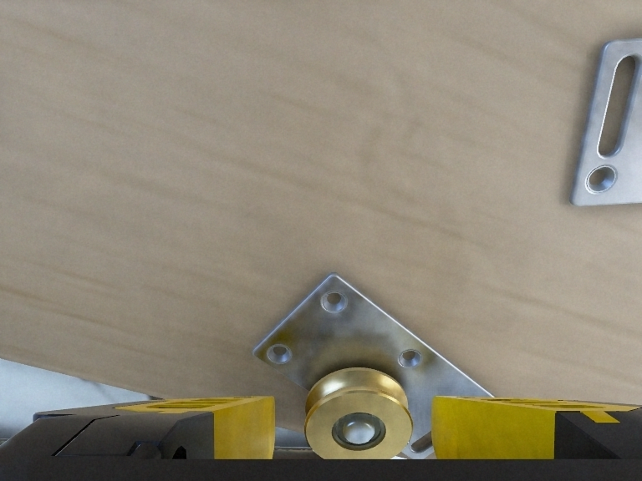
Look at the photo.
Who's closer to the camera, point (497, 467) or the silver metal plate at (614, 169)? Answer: point (497, 467)
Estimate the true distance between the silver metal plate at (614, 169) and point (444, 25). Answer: 2.1 inches
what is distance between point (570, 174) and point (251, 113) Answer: 3.1 inches
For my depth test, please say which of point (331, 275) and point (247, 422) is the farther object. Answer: point (331, 275)
